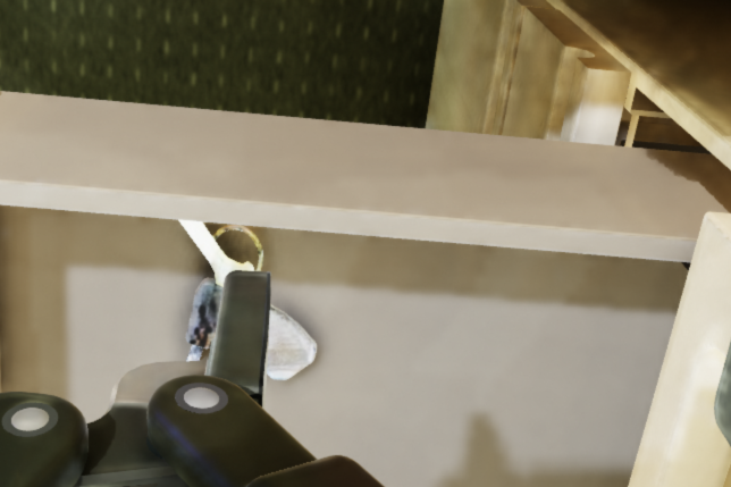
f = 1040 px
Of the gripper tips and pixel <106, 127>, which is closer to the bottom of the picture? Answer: The gripper tips.
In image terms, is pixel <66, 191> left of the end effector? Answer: Yep.
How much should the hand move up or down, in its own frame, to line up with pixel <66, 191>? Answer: Down by 1.1 inches.
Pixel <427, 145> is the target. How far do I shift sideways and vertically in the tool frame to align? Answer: Right by 0.5 inches, down by 1.5 inches.
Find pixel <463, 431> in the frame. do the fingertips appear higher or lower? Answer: Higher.
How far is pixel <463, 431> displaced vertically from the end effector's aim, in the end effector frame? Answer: Down by 6.8 inches.
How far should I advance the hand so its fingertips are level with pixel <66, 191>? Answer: 5.7 inches.
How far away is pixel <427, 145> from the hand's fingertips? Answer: 8.9 inches.
